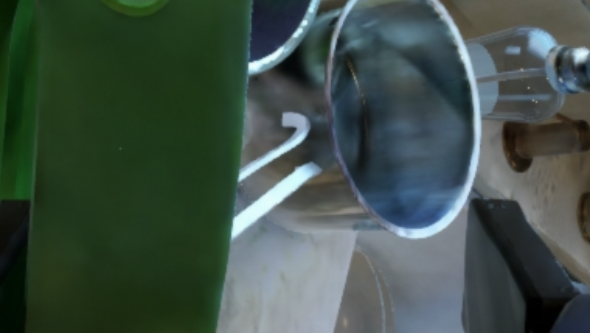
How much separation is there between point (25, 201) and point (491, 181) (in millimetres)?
878

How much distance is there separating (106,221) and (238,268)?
61.4cm

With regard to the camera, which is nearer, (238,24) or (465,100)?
(238,24)

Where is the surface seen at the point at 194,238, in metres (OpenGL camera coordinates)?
(-0.013, -0.009, -0.141)

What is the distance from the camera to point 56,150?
0.129 meters

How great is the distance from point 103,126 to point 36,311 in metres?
0.023

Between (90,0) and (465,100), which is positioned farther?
(465,100)

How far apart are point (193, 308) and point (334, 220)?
584mm

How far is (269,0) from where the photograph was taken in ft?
2.371

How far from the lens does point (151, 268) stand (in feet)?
0.450

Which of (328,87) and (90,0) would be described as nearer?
(90,0)

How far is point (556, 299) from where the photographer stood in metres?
0.125

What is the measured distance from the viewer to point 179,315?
14.0 centimetres

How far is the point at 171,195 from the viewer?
5.45 inches

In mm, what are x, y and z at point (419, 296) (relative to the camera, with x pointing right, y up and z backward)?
(131, -136, -1160)

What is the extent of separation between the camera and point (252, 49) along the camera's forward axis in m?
0.690

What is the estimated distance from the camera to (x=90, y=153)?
0.131m

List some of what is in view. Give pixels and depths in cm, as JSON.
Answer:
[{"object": "clear soap pump bottle", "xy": [537, 72], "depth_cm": 81.7}, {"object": "steel pot", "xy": [343, 111], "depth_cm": 83.3}]
